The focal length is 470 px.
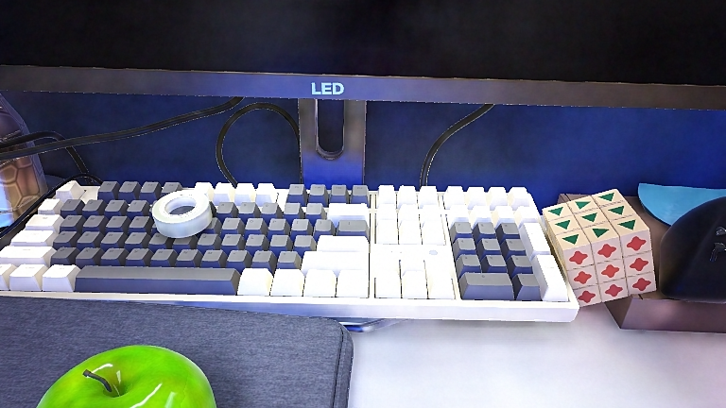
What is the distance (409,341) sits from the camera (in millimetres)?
342

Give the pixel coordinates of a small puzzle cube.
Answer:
[591,255]

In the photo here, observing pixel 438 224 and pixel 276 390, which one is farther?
pixel 438 224

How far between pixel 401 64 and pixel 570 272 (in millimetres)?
193

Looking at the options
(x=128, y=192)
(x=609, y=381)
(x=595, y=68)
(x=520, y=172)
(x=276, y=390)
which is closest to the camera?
(x=276, y=390)

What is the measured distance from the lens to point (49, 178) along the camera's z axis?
1.621 feet

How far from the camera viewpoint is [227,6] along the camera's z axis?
274mm

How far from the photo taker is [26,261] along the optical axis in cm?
35.2

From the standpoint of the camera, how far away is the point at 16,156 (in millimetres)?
361

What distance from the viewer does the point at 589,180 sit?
0.485m

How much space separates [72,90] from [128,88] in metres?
0.036

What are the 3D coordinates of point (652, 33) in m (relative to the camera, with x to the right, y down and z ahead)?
(0.176, -0.104, 0.283)

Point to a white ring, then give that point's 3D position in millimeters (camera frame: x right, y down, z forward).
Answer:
(184, 213), at (-140, 8, 367)

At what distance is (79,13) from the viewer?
0.275m

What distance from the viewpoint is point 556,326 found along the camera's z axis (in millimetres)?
360

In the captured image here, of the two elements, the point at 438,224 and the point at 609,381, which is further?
the point at 438,224

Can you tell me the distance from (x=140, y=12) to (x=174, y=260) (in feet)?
0.582

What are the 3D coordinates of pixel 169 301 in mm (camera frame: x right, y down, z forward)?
(-138, 70, 333)

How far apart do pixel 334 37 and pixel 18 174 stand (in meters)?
0.311
